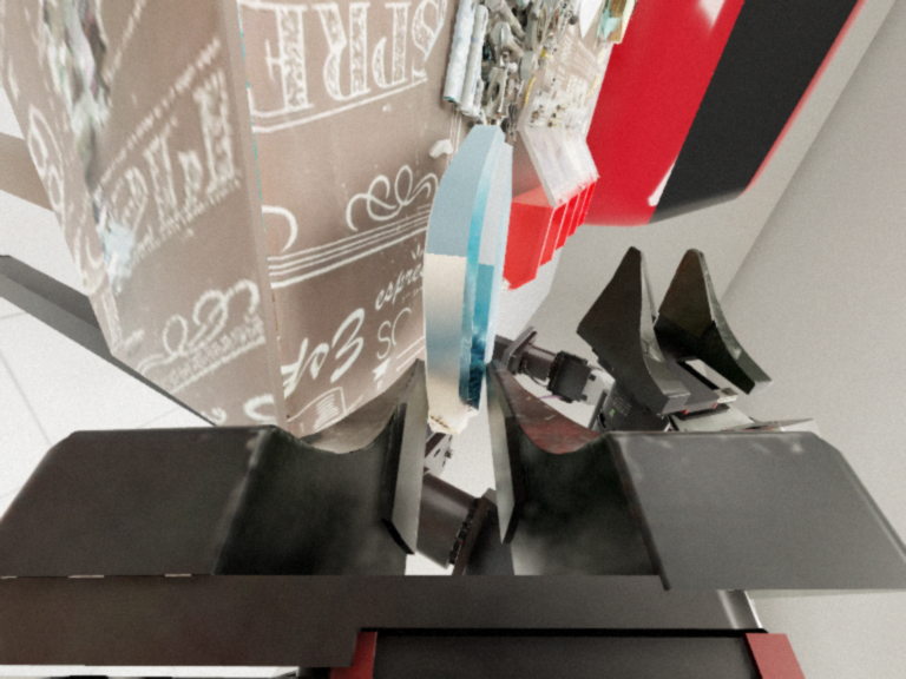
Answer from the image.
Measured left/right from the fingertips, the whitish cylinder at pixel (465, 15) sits 0.5 cm right.
